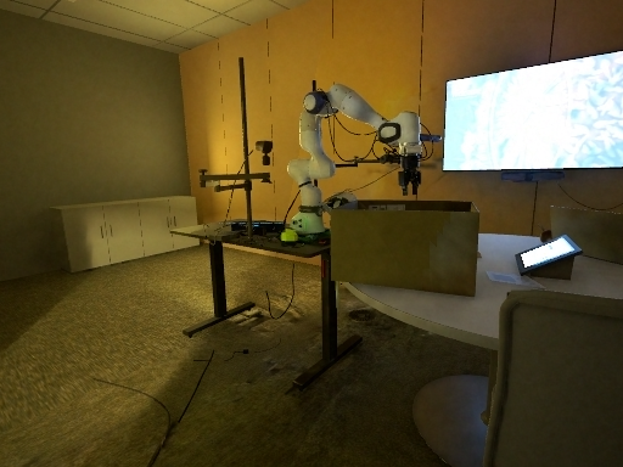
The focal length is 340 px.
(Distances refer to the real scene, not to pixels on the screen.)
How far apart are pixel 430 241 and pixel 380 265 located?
180mm

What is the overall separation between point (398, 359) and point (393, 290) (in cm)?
106.9

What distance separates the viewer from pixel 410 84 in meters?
2.941

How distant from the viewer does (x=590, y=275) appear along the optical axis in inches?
48.59

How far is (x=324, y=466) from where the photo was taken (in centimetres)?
131.0

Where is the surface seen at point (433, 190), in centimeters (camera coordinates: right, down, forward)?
(105.7, -37.3, 296.8)

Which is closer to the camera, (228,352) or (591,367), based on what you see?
(591,367)

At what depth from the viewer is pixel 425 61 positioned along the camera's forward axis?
2836 mm

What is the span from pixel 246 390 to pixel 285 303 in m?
1.143

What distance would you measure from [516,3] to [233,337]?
3.033 metres

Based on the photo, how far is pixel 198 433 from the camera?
58.54 inches

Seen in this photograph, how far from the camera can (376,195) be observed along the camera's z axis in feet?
10.887

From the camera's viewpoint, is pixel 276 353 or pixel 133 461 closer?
pixel 133 461

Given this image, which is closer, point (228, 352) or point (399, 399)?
point (399, 399)

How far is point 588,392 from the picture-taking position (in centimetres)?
53.3

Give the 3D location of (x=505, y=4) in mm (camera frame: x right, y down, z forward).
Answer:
(1377, -1627, 2435)

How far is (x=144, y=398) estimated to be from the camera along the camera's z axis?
5.660 feet
